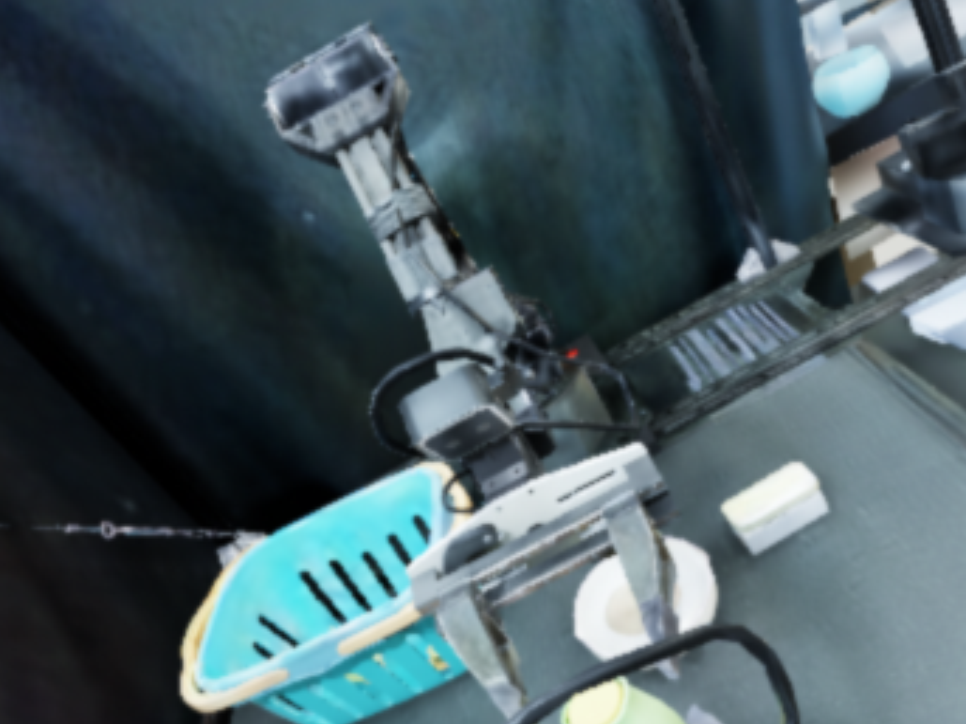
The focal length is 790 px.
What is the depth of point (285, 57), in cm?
80.3
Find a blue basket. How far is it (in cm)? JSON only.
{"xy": [218, 629], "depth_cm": 70.4}
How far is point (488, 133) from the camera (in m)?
0.883
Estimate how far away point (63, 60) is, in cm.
73.4
